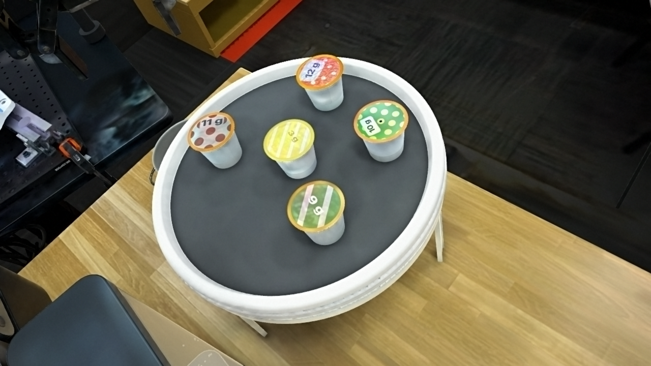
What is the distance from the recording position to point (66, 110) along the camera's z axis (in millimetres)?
931

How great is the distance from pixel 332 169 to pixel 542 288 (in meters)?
0.294

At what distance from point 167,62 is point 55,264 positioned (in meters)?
1.627

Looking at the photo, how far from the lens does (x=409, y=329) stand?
56.6cm

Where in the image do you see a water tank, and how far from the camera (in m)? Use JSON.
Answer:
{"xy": [169, 338], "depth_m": 0.351}

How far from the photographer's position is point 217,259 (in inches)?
17.82

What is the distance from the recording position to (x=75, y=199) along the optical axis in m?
1.841

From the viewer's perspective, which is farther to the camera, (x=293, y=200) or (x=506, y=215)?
(x=506, y=215)

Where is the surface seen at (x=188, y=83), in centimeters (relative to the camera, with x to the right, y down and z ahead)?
(-59.4, -43.5, 206.9)

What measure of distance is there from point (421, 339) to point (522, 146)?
113.5 cm

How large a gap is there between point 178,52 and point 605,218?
185.0 cm

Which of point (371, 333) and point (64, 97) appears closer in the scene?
point (371, 333)

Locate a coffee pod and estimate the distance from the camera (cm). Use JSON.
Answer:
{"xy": [323, 96], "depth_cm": 50.0}

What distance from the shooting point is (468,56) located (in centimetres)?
178.5

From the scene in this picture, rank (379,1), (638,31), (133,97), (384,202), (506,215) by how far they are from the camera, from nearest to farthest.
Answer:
(384,202)
(506,215)
(133,97)
(638,31)
(379,1)

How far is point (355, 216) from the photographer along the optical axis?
0.444m

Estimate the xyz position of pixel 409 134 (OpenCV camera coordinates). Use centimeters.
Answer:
(8.5, -4.9, 48.1)

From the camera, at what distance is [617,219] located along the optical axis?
4.352 ft

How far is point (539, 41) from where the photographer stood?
174.6 centimetres
